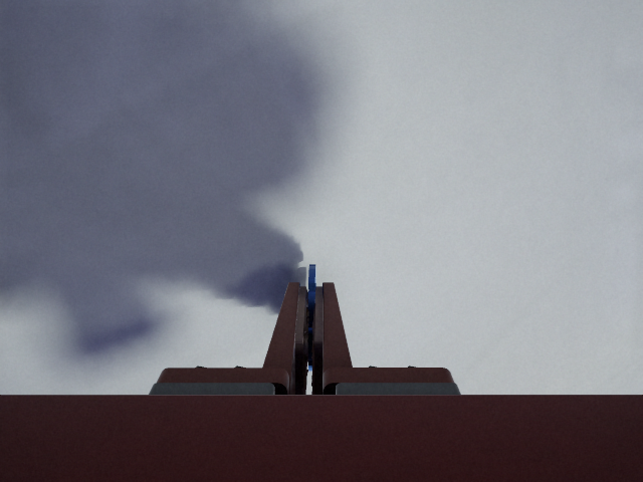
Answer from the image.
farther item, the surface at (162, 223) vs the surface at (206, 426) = The surface at (162, 223).
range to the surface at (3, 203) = 15.6 cm.
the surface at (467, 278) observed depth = 25.3 cm.
